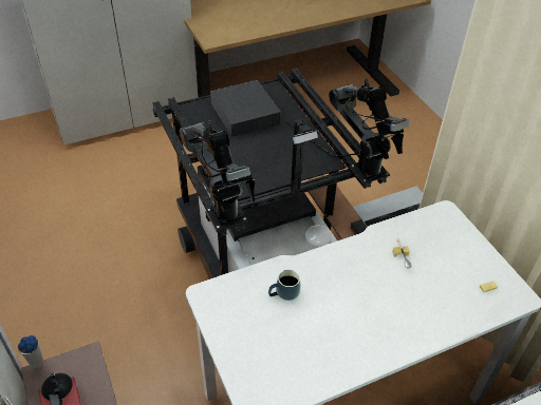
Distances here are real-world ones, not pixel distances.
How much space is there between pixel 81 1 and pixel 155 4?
1.342 ft

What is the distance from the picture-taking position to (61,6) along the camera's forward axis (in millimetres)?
3288

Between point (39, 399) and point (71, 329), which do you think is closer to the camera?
point (39, 399)

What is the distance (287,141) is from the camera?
2.640 meters

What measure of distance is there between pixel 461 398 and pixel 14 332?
6.920 ft

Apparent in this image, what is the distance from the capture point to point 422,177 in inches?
149.20

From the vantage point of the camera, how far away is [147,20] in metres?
3.544

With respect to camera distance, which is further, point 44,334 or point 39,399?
point 44,334

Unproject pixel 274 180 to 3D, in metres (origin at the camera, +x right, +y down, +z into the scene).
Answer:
(0.015, -0.086, 2.469)

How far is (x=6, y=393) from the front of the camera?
192.0 cm

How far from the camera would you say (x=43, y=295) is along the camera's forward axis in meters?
3.125

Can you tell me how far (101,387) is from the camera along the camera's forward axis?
216.0 cm

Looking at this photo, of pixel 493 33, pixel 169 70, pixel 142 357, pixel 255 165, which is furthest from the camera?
pixel 169 70

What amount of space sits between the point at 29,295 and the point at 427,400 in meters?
1.996

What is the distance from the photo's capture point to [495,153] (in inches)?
99.31

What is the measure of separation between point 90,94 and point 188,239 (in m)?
1.164

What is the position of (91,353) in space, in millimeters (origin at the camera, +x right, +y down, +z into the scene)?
(-652, 552, 2252)

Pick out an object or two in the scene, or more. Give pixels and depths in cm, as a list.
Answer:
- dark blue mug (284, 289): 216.7 cm
- cup (37, 354): 212.1 cm
- red box (72, 396): 206.8 cm
